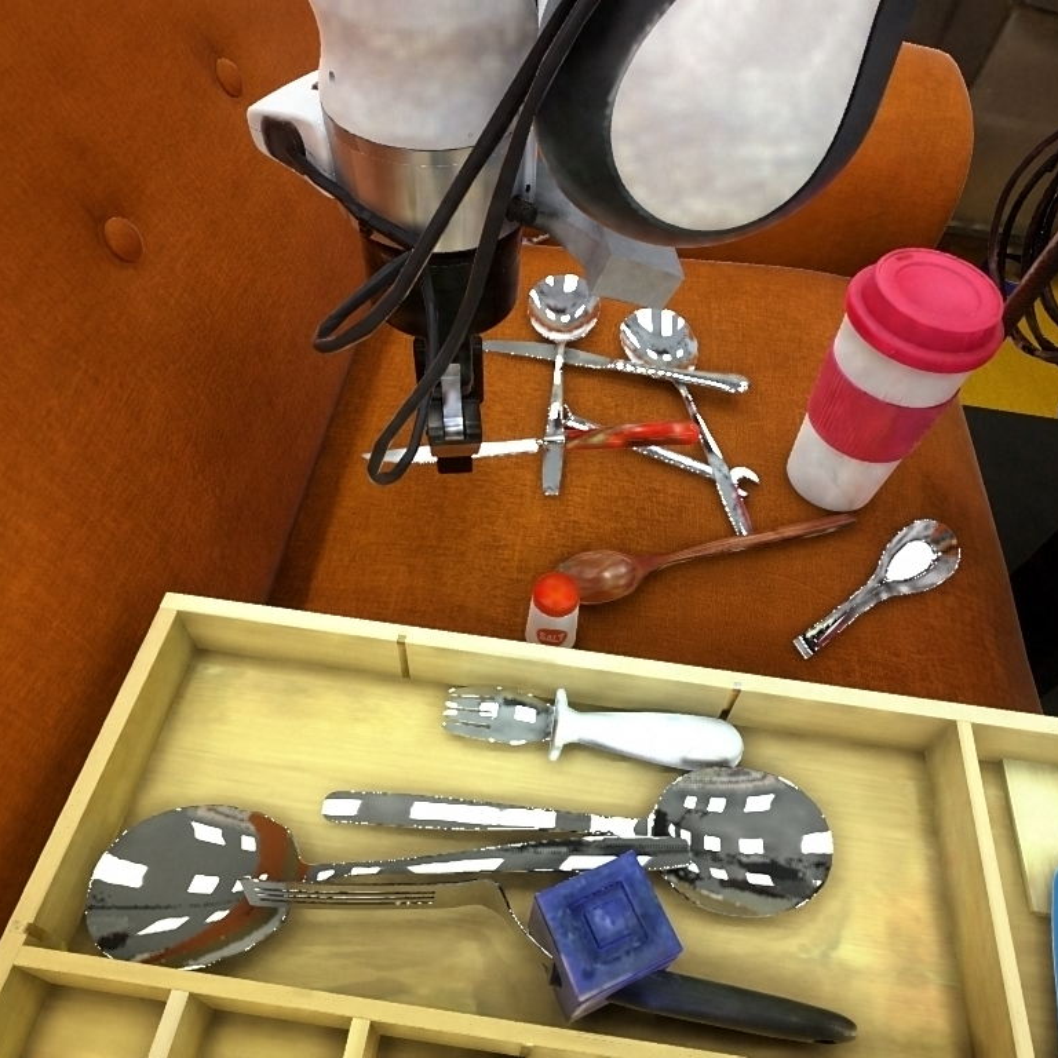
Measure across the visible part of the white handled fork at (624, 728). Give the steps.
Real size: about 13.2 cm
Edges: (446, 716), (740, 737)
Size in pixels = sqrt((740 - 446)^2 + (737 - 716)^2) = 295 px
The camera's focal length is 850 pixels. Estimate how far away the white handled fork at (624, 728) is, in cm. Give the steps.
Depth = focal length * real size / size in pixels = 850 * 13.2 / 295 = 38.0 cm
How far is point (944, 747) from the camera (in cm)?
38.0
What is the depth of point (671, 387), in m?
0.70
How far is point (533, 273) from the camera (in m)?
0.78
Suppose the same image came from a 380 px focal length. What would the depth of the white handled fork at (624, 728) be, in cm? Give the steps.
Depth = focal length * real size / size in pixels = 380 * 13.2 / 295 = 17.0 cm
